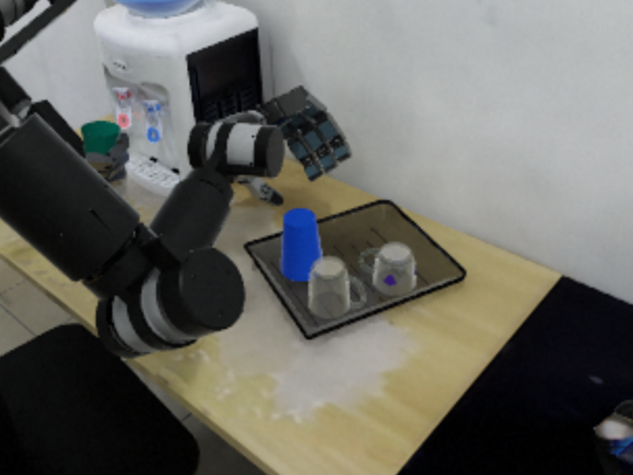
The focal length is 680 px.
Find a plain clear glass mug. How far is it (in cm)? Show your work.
Pixel: (332, 284)
Endpoints: (337, 256), (337, 320)
Size in pixels = 320 − 256 = 64 px
True size ≈ 10.4 cm
Distance from the camera = focal length × true size ÷ size in pixels = 680 × 10.4 ÷ 64 = 110.5 cm
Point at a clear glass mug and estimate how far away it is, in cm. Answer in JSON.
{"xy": [398, 261], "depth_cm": 112.4}
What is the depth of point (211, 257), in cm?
59.8
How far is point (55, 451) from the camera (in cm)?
132.9
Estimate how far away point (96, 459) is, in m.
1.31
